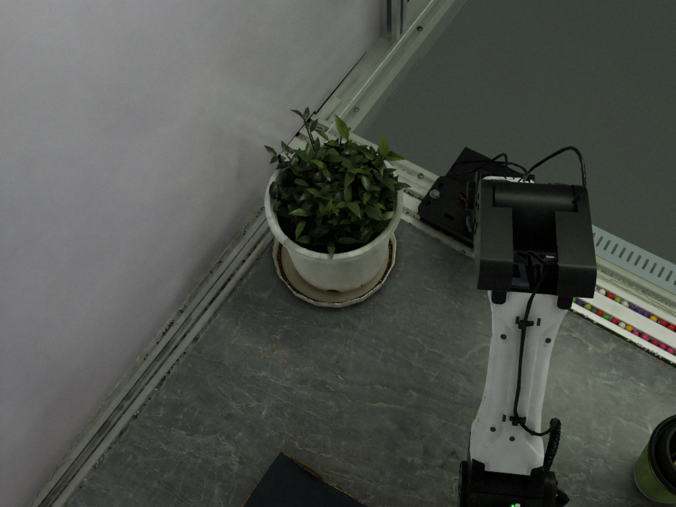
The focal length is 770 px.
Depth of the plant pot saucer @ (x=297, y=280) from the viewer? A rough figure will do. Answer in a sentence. From where the picture was taken, the plant pot saucer @ (x=297, y=280) is about 104 cm away.
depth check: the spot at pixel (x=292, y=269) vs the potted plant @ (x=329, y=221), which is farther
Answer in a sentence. When the spot at pixel (x=292, y=269) and the potted plant @ (x=329, y=221) are compared by camera distance, the farther is the spot at pixel (x=292, y=269).
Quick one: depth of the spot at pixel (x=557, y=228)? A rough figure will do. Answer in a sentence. The spot at pixel (x=557, y=228) is at a depth of 63 cm.
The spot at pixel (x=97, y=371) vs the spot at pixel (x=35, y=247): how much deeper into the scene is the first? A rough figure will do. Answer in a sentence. How much farther the spot at pixel (x=97, y=371) is than the spot at pixel (x=35, y=247) from the camera: 22 cm.
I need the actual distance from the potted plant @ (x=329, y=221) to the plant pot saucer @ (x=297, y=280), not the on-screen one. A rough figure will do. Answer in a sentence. The plant pot saucer @ (x=297, y=280) lies at a distance from the potted plant @ (x=329, y=221) of about 18 cm.
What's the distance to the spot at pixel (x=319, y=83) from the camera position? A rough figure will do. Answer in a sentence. The camera sees the spot at pixel (x=319, y=83) at a depth of 114 cm.
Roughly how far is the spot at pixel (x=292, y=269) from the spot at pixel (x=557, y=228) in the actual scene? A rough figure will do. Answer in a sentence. The distance from the spot at pixel (x=292, y=269) to the spot at pixel (x=557, y=228) is 49 cm.
